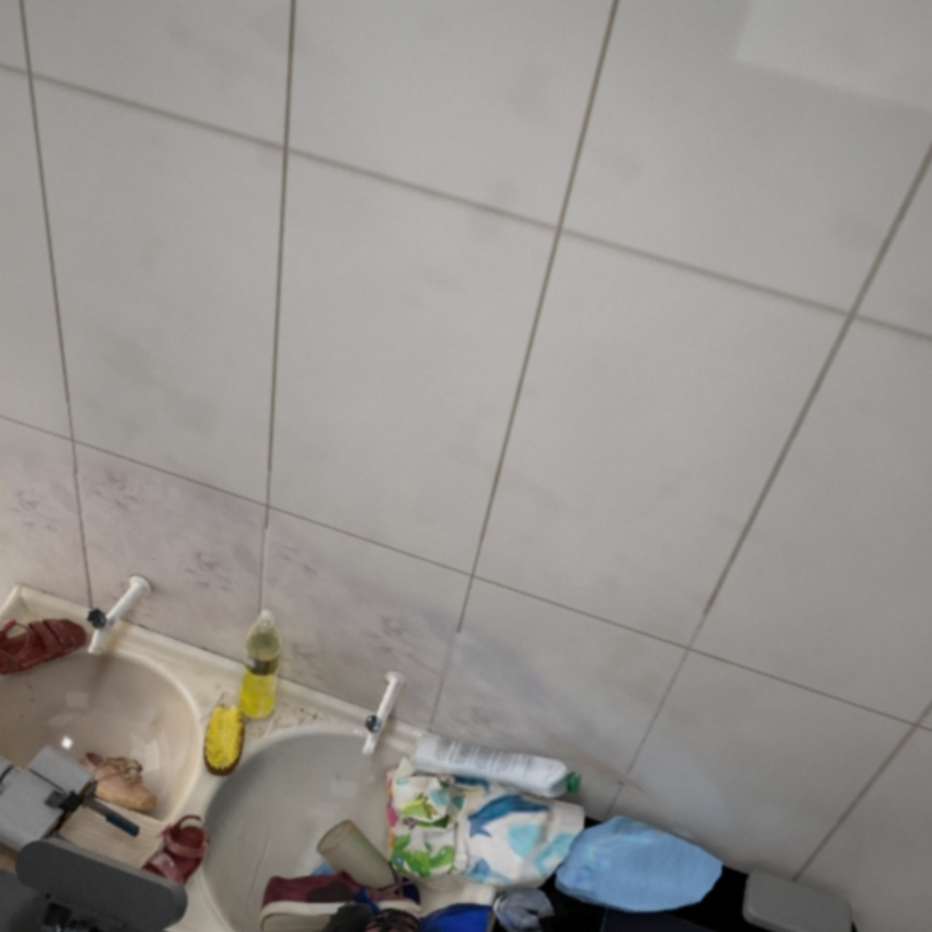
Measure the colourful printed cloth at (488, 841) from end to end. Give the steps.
Real size ≈ 29.9 cm
Edge pixels: (387, 813), (561, 862)
Size in pixels = √((561 - 387)² + (862 - 813)²) = 181 px
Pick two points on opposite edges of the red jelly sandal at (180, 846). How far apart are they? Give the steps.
Real size ≈ 8.3 cm
Edge pixels: (155, 835), (204, 858)
Size in pixels = √((204 - 155)² + (858 - 835)²) = 54 px
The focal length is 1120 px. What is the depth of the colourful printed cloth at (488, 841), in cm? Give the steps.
Depth = focal length · real size / size in pixels = 1120 · 29.9 / 181 = 185.0 cm
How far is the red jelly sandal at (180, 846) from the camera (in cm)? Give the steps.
Depth = focal length · real size / size in pixels = 1120 · 8.3 / 54 = 172.1 cm
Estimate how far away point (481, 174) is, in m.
1.204
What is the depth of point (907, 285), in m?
1.137
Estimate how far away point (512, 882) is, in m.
1.731
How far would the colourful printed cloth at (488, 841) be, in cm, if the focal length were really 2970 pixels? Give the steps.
Depth = focal length · real size / size in pixels = 2970 · 29.9 / 181 = 490.6 cm
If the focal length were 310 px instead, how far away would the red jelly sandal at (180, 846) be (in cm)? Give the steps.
Depth = focal length · real size / size in pixels = 310 · 8.3 / 54 = 47.6 cm
